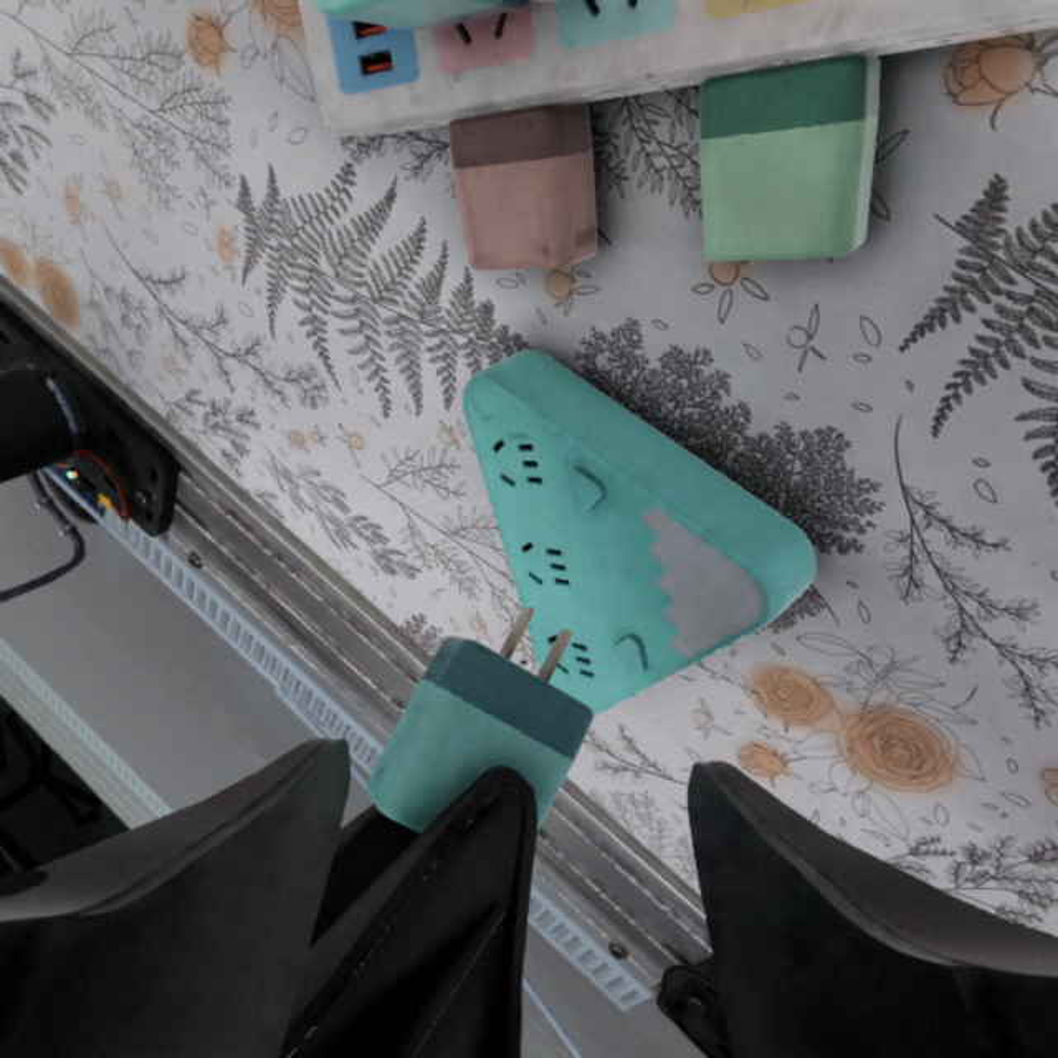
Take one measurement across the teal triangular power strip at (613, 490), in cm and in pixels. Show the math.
True size ≈ 12.4 cm
Edges: (541, 352), (703, 659)
Size in pixels = √((703 - 541)² + (659 - 352)²) = 347 px
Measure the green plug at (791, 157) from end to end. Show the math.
True size ≈ 4.4 cm
Edges: (700, 157), (874, 157)
Size in pixels = 874 - 700 = 174 px
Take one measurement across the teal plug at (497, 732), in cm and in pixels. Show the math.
True size ≈ 4.4 cm
Edges: (415, 689), (569, 770)
Size in pixels = √((569 - 415)² + (770 - 689)²) = 174 px
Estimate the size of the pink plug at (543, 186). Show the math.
True size ≈ 4.4 cm
Edges: (456, 195), (593, 182)
Size in pixels = √((593 - 456)² + (195 - 182)²) = 138 px
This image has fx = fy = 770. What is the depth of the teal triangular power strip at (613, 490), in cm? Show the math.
Distance from the camera = focal length × true size / size in pixels = 770 × 12.4 / 347 = 27.5 cm
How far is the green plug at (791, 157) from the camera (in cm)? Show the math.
Distance from the camera = focal length × true size / size in pixels = 770 × 4.4 / 174 = 19.5 cm
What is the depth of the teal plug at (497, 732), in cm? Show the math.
Distance from the camera = focal length × true size / size in pixels = 770 × 4.4 / 174 = 19.5 cm
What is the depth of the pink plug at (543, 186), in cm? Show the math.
Distance from the camera = focal length × true size / size in pixels = 770 × 4.4 / 138 = 24.6 cm
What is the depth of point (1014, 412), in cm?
22.0
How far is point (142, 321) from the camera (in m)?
0.422
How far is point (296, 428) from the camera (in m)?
0.392
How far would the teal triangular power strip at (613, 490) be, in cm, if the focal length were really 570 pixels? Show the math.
Distance from the camera = focal length × true size / size in pixels = 570 × 12.4 / 347 = 20.4 cm
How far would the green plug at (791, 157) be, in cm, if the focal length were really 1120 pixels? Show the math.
Distance from the camera = focal length × true size / size in pixels = 1120 × 4.4 / 174 = 28.3 cm
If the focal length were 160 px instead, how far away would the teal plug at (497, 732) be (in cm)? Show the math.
Distance from the camera = focal length × true size / size in pixels = 160 × 4.4 / 174 = 4.0 cm
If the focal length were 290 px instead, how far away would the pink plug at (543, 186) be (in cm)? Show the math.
Distance from the camera = focal length × true size / size in pixels = 290 × 4.4 / 138 = 9.2 cm
